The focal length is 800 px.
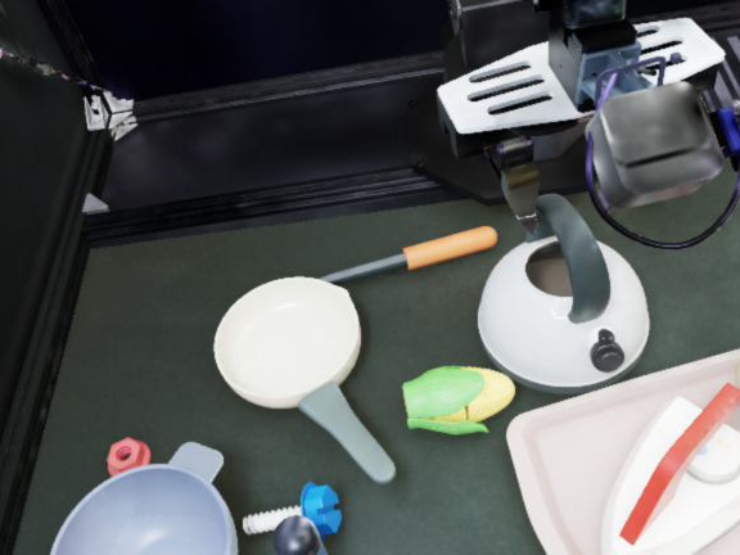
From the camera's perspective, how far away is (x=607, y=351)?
0.53 meters

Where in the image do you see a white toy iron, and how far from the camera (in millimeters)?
(662, 499), 469 millimeters

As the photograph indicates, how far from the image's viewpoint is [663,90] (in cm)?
36.6

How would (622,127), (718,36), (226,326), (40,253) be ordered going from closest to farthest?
(622,127)
(226,326)
(40,253)
(718,36)

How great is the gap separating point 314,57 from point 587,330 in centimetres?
49.6

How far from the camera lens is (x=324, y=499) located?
20.58 inches

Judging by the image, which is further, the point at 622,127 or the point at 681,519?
the point at 681,519

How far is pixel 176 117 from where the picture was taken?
2.901ft

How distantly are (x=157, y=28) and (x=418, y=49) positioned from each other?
29.6 centimetres

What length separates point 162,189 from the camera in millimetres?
811

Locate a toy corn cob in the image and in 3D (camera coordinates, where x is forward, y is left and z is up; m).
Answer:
(447,388), at (0.555, -0.053, -0.077)

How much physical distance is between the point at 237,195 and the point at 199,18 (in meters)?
0.21

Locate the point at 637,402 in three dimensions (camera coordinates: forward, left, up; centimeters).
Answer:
(57.0, -18.8, -8.8)

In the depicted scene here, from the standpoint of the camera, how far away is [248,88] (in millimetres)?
876

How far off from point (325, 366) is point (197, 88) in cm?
41.9

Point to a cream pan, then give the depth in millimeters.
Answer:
[306,317], 666 millimeters

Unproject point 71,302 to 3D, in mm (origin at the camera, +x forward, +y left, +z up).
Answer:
(719, 272, -23)

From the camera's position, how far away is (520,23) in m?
0.66

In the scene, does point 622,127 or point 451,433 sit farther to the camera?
point 451,433

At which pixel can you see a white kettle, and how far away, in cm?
(547, 289), 63.4 cm

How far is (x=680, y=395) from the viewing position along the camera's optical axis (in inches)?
22.38
